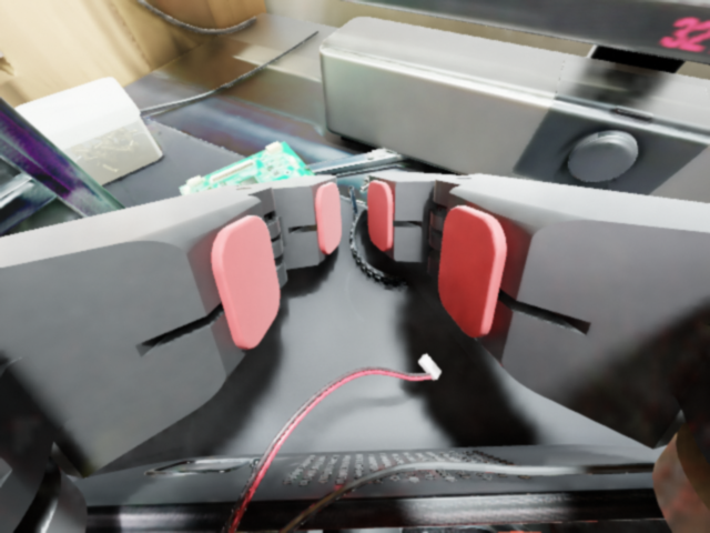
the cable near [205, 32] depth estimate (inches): 12.7
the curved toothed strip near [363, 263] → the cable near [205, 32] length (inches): 15.1
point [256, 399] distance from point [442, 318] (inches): 4.1
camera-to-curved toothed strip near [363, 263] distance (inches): 6.1
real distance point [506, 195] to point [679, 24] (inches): 4.6
